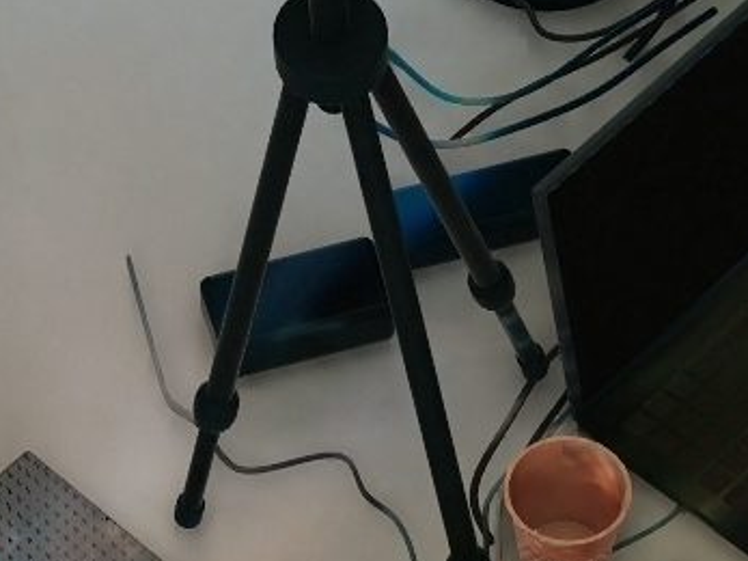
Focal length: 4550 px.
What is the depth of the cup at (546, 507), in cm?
257.8
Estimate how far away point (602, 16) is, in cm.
290.6
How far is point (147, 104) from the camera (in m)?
2.886
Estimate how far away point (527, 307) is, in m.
2.778
